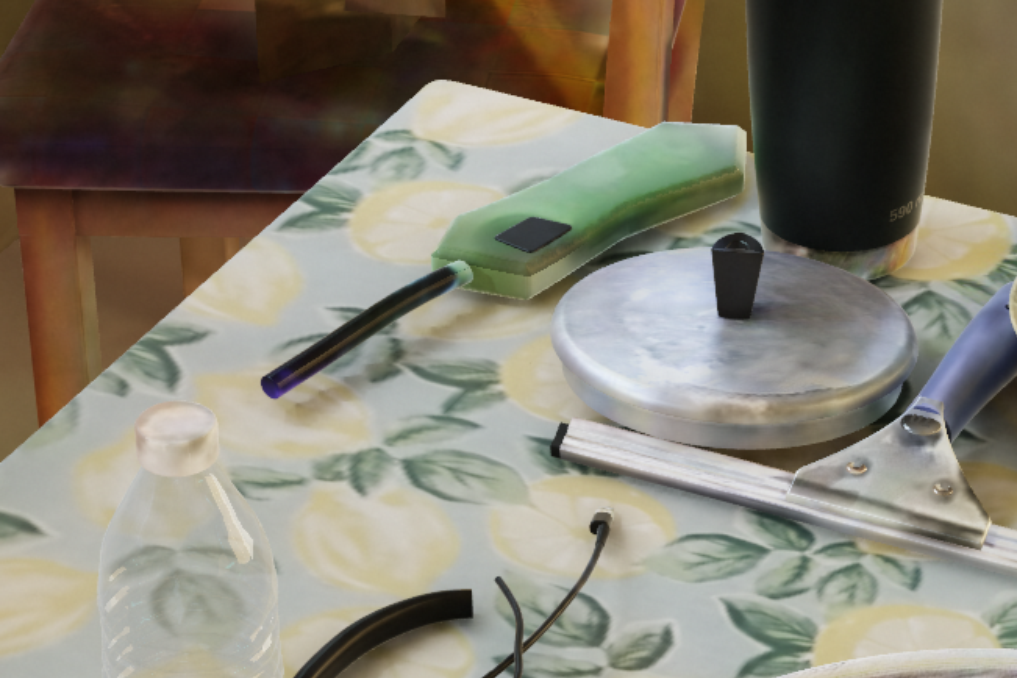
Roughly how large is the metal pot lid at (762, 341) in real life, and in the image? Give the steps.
Real size ≈ 15.6 cm
Endpoints: (551, 341), (918, 341)
Apparent size = 918 - 551 = 367 px
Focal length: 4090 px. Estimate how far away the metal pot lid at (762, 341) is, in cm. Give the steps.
Depth = focal length * real size / apparent size = 4090 * 15.6 / 367 = 173.9 cm
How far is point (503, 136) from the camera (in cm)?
195.0
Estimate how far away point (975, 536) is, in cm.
164.3
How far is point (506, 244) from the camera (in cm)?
182.7
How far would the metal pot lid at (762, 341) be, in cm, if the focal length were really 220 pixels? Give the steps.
Depth = focal length * real size / apparent size = 220 * 15.6 / 367 = 9.4 cm
